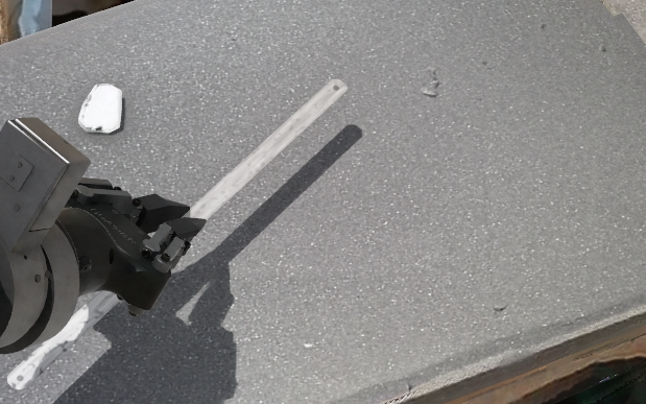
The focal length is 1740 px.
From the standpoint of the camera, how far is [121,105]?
1.18m

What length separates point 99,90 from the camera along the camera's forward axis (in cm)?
117.6

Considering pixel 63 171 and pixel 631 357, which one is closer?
pixel 63 171

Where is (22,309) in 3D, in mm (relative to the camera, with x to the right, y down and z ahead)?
(-148, 53, 855)

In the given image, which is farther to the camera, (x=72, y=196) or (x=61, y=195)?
(x=72, y=196)

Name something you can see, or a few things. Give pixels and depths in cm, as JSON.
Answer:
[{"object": "long flat whitish strip", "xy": [310, 107], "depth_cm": 114.4}]

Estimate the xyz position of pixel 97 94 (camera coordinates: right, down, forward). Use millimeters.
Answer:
(-152, -73, 1174)

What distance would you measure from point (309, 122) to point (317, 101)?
1.8 cm

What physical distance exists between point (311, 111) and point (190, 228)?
14.2 cm

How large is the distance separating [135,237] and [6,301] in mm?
152

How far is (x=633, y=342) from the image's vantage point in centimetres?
125.6

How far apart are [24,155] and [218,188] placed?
0.27 metres

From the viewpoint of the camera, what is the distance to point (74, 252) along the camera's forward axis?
0.90 metres

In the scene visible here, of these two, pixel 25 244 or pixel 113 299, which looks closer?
pixel 25 244

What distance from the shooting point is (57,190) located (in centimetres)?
84.5

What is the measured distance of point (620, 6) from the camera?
1.28 m

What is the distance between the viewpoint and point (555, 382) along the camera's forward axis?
1.24m

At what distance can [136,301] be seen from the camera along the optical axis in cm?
97.1
